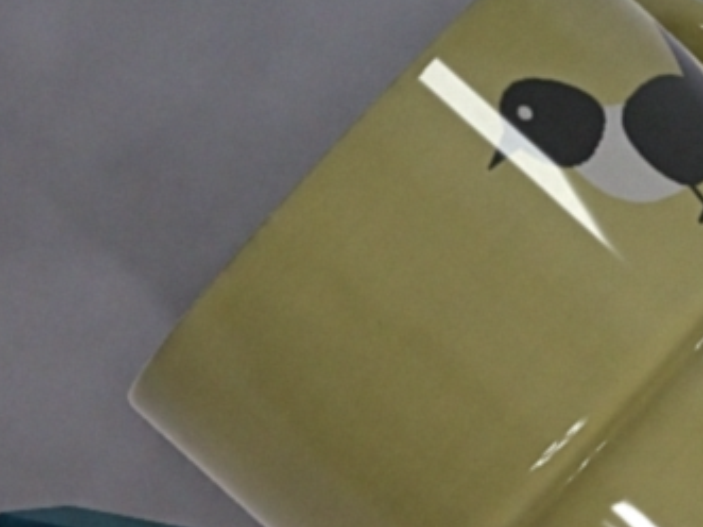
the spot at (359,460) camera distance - 33.8 centimetres
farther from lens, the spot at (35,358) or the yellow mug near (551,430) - the spot at (35,358)
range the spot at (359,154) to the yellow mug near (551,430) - 4.0 centimetres
